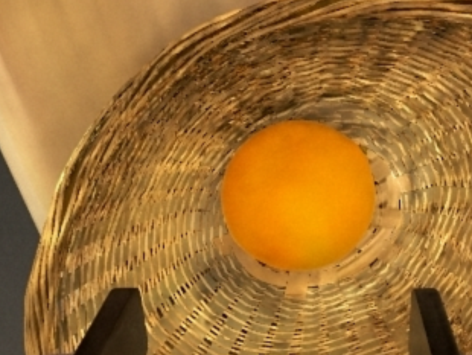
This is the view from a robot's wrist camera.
How wide is the orange fruit, for grasping purposes in centimeters? Write numbers in words. six centimetres
Tell me how far into the scene the orange fruit sits, measured from the camera. Give it in centimeters. Write numbers in words. twenty-two centimetres
